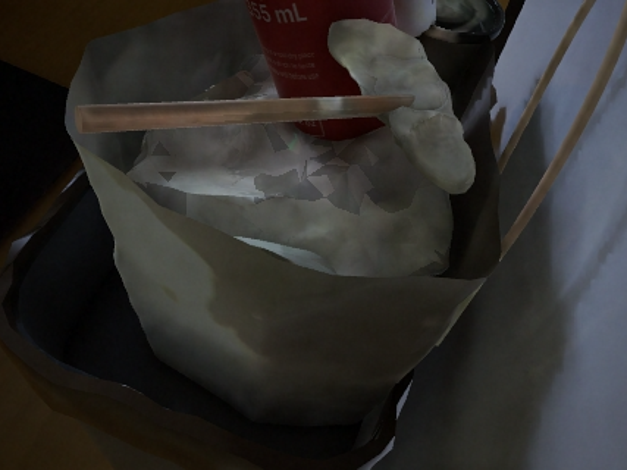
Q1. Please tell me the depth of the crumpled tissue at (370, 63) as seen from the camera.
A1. about 22.2 cm

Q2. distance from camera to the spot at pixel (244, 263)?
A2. about 20.2 cm

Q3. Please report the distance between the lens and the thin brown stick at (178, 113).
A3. about 16.2 cm

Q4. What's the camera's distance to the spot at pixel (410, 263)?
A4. about 24.8 cm

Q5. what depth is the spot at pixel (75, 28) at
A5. about 129.6 cm

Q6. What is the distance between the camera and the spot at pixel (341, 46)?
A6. about 22.1 cm

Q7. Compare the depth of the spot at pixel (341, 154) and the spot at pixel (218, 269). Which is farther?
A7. the spot at pixel (341, 154)

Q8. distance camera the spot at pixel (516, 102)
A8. about 41.3 cm

